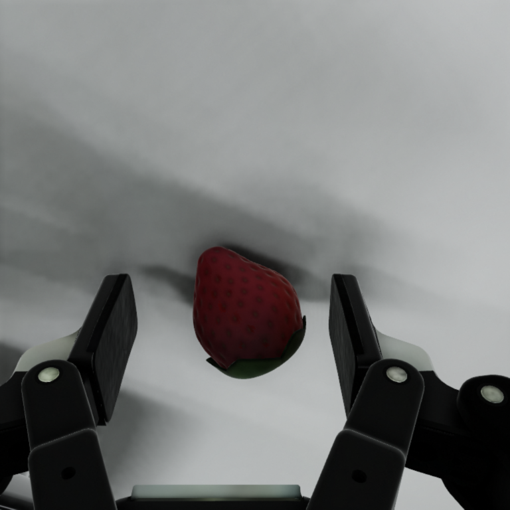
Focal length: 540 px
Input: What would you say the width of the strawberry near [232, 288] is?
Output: 3.3 centimetres
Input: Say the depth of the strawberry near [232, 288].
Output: 14.5 centimetres
